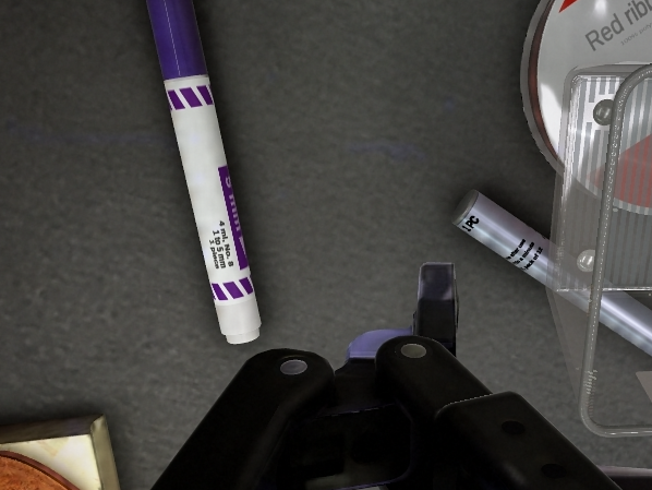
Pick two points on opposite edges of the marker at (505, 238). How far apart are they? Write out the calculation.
Real size ≈ 1.4 cm
Edges: (496, 253), (519, 219)
Apparent size = √((519 − 496)² + (253 − 219)²) = 41 px
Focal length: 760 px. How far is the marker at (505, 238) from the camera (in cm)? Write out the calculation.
Depth = focal length × real size ÷ apparent size = 760 × 1.4 ÷ 41 = 26.0 cm
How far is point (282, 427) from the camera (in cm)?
10.4
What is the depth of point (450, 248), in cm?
28.7
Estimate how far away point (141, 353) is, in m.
0.284
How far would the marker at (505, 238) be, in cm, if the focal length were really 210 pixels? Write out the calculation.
Depth = focal length × real size ÷ apparent size = 210 × 1.4 ÷ 41 = 7.2 cm
